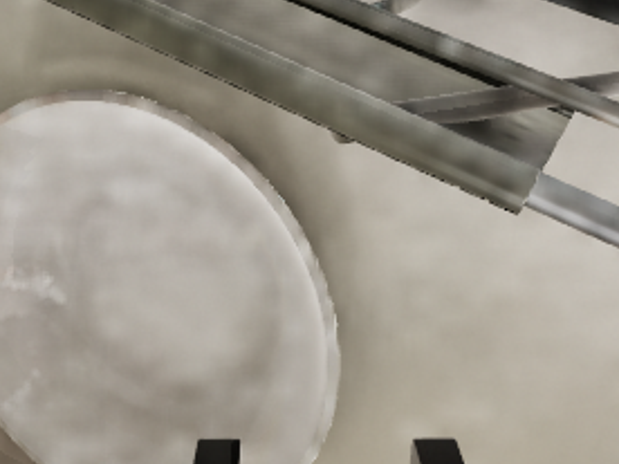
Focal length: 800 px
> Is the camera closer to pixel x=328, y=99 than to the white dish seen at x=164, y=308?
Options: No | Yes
Yes
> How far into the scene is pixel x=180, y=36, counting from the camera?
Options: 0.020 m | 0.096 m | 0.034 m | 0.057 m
0.096 m
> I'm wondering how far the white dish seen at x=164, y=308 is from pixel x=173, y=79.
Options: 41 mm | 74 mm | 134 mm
74 mm
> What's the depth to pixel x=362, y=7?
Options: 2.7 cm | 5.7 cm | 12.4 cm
12.4 cm
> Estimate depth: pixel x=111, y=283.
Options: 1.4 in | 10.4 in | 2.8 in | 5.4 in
10.4 in
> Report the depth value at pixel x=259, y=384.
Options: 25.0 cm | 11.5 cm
25.0 cm
